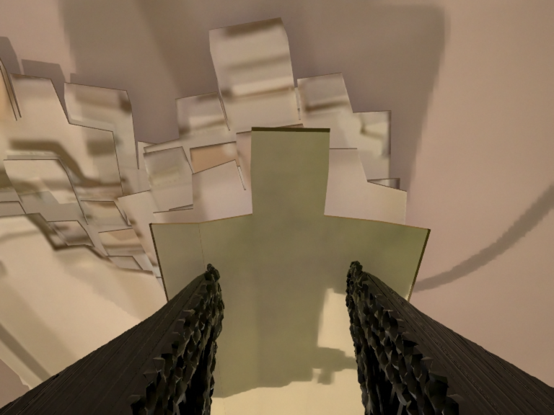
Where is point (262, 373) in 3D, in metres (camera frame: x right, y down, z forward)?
(-0.006, 0.068, 0.162)

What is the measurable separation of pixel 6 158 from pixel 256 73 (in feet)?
0.302

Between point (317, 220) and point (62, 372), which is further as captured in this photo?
point (317, 220)

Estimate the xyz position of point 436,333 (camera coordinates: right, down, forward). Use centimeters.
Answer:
(2.9, 2.3, 7.3)

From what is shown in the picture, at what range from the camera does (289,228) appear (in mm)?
117

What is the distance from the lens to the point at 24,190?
0.139 meters

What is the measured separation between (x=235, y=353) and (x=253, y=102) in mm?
93

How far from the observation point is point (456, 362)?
6.4 centimetres

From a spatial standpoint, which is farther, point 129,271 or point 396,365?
point 129,271

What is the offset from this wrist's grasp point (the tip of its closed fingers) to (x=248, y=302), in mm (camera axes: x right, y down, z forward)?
(-12, 9, 16)

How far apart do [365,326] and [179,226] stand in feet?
0.185

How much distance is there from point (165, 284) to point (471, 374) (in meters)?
0.092

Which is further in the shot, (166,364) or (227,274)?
(227,274)

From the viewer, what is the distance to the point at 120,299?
0.152m

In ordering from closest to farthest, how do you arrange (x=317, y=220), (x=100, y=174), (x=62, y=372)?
1. (x=62, y=372)
2. (x=317, y=220)
3. (x=100, y=174)

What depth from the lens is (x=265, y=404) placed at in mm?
176

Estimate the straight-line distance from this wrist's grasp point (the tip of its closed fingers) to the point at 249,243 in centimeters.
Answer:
1.6

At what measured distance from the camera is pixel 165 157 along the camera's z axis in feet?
0.393

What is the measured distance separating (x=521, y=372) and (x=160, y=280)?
0.396 feet

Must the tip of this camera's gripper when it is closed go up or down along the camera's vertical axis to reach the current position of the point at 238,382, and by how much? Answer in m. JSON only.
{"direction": "down", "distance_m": 0.048}

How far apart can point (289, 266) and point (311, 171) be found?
0.118 feet

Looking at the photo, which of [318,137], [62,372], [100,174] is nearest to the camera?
[62,372]

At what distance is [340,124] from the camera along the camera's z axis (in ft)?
0.380

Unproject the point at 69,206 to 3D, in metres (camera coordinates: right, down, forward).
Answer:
(-0.075, 0.000, 0.143)

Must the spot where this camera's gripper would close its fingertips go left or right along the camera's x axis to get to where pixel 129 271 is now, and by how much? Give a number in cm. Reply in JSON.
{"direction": "left", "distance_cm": 5.4}

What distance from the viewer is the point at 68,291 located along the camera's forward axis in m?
0.156

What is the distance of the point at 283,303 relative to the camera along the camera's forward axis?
136 mm
